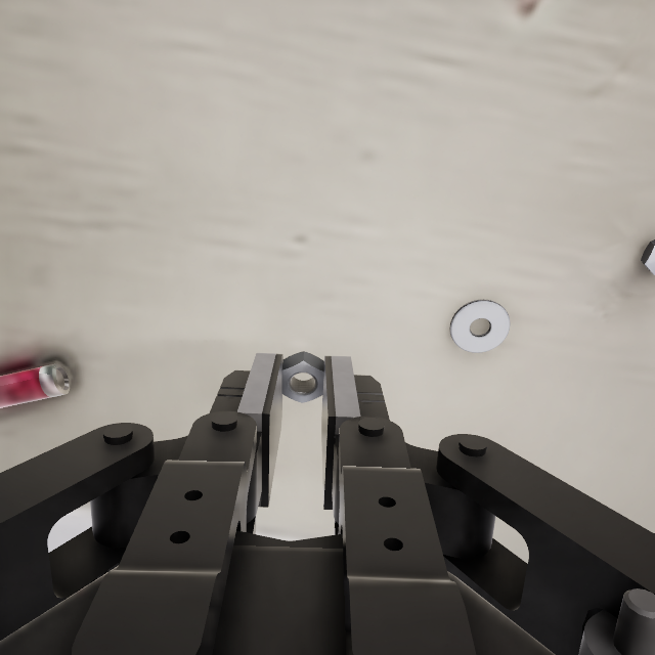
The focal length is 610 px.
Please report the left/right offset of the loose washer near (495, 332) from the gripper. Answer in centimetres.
right 6.4 cm

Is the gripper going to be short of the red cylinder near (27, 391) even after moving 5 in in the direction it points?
no

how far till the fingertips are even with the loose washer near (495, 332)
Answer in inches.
approximately 2.2 in

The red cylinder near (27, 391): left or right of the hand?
left

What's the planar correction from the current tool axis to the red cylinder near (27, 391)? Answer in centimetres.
left 9.7 cm / down 2.2 cm

